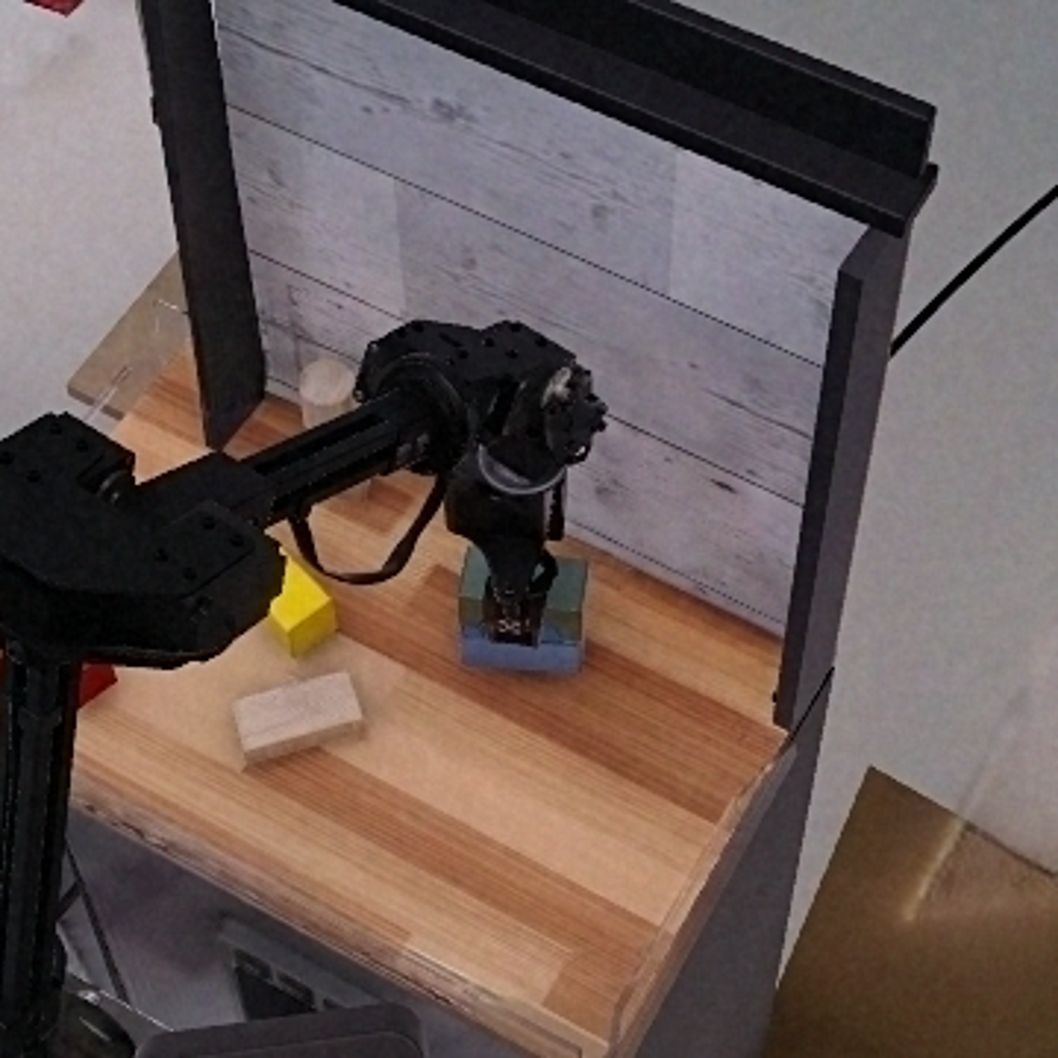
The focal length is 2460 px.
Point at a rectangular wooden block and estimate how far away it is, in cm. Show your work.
Pixel: (263, 739)
Endpoints: (238, 733), (357, 699)
Size in the image = √((357 − 238)² + (733 − 699)²) = 124 px
Physical size ≈ 6.0 cm
Distance from the camera = focal length × physical size / size in the image = 2460 × 6.0 / 124 = 119.0 cm
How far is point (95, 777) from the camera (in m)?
1.20
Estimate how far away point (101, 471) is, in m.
0.82
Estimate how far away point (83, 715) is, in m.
1.22
